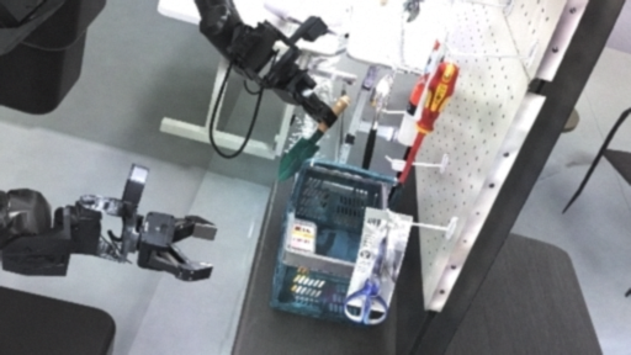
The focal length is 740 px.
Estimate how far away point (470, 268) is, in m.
1.071
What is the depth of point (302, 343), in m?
1.369
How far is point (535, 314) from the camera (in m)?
1.604
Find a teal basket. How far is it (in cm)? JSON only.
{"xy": [338, 250], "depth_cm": 160.6}
